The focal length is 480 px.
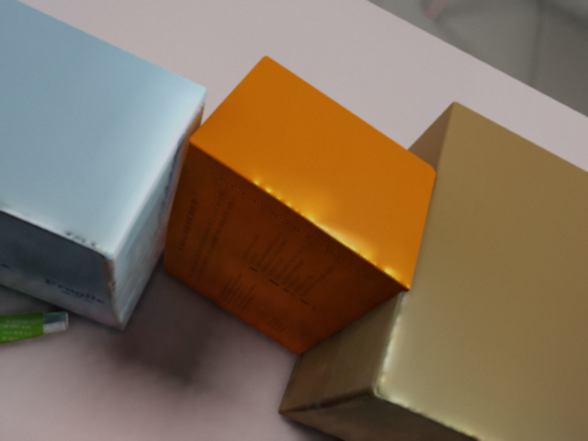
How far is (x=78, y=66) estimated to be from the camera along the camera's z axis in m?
0.368

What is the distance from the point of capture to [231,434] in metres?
0.550

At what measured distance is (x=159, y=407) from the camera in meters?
0.539

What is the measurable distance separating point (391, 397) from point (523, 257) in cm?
18.1

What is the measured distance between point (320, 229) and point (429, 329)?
112 millimetres

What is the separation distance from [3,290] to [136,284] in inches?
6.53

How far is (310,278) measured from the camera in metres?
0.433

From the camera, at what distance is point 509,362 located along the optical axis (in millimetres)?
374

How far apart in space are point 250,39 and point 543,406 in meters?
0.668

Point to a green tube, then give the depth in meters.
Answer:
(16, 324), 0.513 meters

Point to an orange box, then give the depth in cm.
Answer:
(267, 296), 50.6 cm

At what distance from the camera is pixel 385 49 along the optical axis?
2.889ft

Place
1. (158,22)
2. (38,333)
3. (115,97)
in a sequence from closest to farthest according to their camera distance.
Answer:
(115,97) → (38,333) → (158,22)

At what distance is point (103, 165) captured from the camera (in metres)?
0.343

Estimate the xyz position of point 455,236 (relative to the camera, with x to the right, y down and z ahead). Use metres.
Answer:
(0.136, 0.014, 0.406)

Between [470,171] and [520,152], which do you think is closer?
[470,171]

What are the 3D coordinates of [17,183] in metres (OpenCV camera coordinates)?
(-0.184, -0.025, 0.322)

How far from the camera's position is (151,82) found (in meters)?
0.381

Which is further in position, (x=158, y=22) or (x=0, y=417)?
(x=158, y=22)
